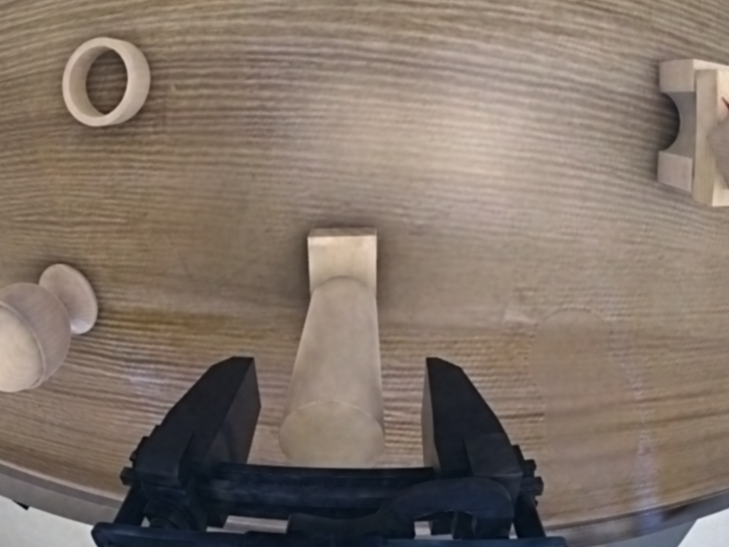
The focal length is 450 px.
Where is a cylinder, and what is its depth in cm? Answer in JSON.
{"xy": [341, 387], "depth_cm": 11.9}
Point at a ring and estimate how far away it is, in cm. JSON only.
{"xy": [73, 66], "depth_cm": 16.4}
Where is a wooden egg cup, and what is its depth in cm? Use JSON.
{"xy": [60, 286], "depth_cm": 20.6}
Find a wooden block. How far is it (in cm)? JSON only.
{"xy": [683, 85], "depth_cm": 16.0}
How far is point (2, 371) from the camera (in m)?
0.147
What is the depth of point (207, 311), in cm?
22.0
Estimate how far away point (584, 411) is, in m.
0.243
